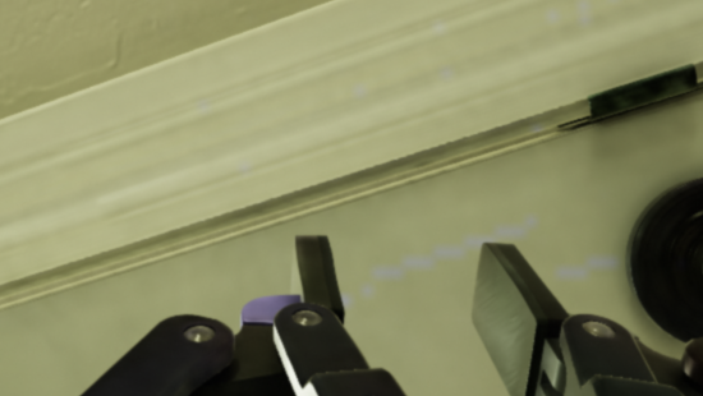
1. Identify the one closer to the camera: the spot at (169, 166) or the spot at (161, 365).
the spot at (161, 365)
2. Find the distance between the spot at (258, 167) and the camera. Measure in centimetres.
27.8 cm
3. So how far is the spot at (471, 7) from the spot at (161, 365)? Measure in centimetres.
20.1 cm
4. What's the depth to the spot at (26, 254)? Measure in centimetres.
28.4 cm
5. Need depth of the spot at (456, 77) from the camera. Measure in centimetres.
27.5 cm
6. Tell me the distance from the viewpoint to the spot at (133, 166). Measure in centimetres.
28.0 cm
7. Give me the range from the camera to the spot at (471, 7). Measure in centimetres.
26.8 cm
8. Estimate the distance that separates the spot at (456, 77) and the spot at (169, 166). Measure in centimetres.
11.7 cm
